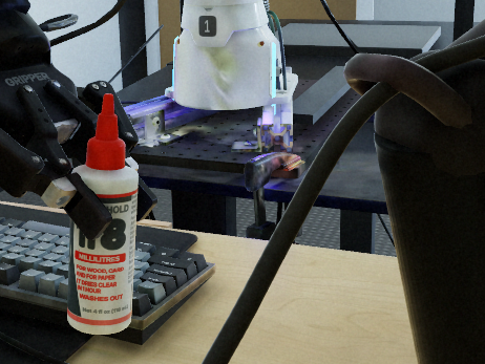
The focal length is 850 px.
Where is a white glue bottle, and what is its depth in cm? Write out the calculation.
Pixel: (103, 271)
Edge pixels: (99, 334), (105, 170)
Span in the image = √((105 - 99)² + (334 - 170)²) = 164 px
True span ≈ 10.4 cm
Depth = focal length · true span / span in the image = 850 · 10.4 / 164 = 53.9 cm
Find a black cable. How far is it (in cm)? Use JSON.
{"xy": [220, 358], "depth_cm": 22.8}
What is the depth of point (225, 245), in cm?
82.1
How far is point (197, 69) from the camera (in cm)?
117.2
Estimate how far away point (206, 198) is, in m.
1.17
